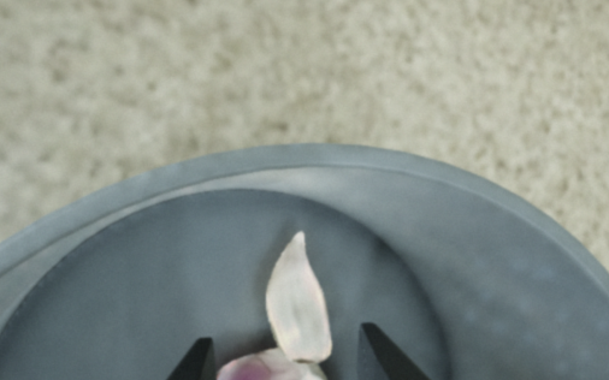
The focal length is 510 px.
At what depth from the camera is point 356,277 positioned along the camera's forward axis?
0.175 meters

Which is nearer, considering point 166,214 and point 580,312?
point 580,312

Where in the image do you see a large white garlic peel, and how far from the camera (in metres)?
(287, 286), 0.164 metres

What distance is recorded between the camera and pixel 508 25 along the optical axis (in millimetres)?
196

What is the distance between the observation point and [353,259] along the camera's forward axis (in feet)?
0.572

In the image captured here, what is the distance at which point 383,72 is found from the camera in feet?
0.593

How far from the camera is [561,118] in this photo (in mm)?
204

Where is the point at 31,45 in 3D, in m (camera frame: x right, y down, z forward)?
(-0.078, -0.042, 0.147)

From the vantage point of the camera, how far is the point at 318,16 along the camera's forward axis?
17.3 cm

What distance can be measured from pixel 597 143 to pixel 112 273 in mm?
190

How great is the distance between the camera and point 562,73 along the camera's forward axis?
20.4 cm

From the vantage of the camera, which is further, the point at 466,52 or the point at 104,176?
the point at 466,52

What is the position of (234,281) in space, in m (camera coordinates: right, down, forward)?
(-0.022, 0.029, 0.162)

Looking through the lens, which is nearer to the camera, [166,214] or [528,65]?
[166,214]

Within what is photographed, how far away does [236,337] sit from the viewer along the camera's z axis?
162mm

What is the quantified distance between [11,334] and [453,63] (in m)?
0.169

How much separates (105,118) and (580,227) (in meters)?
0.183

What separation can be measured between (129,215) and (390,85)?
98 millimetres
